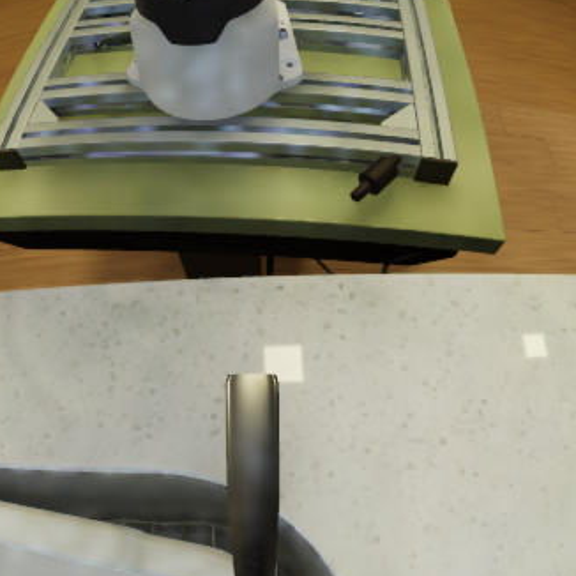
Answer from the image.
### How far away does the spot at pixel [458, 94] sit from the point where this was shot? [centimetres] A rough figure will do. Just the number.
57

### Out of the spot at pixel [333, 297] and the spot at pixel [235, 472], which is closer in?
spot at pixel [235, 472]

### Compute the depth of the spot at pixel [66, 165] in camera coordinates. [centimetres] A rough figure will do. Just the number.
51

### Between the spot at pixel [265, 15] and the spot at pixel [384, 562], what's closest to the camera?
spot at pixel [384, 562]

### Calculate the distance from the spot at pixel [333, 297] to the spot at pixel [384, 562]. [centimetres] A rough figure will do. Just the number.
13

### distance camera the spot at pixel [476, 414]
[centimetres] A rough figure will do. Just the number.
23

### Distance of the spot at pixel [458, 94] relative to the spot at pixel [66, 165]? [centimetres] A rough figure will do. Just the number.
47

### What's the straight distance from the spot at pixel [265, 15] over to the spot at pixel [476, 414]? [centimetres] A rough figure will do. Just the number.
37

